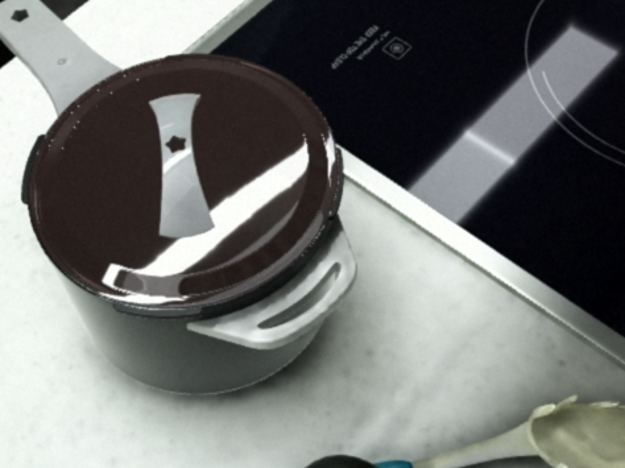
Would you say the pot lid near <198, 216> sits under 20 cm away from the camera?
[A] Yes
[B] No
-> B
How long would a straight line from the pot lid near <198, 216> to pixel <145, 363> be?
[A] 7 cm
[B] 4 cm
-> A
the camera and the pasta server near <615, 455> less than 18 cm apart?
[A] No
[B] Yes
-> A
Find the depth of pixel <288, 292>.
[A] 18 cm
[B] 26 cm
[C] 38 cm
-> C
Can you tell me whether pixel <344, 49> or pixel <484, 451> is closer to the camera?
[A] pixel <484, 451>
[B] pixel <344, 49>
-> A
Where along the depth axis is pixel <448, 426>, counting from the camera?
[A] 26 cm
[B] 43 cm
-> B
Work out how far pixel <145, 363> is from the camera's viewpoint.
[A] 41 cm
[B] 58 cm
[C] 81 cm
-> A
how far between the pasta server near <615, 455> and pixel <484, 451>
In cm, please. Round it.
-> 5 cm
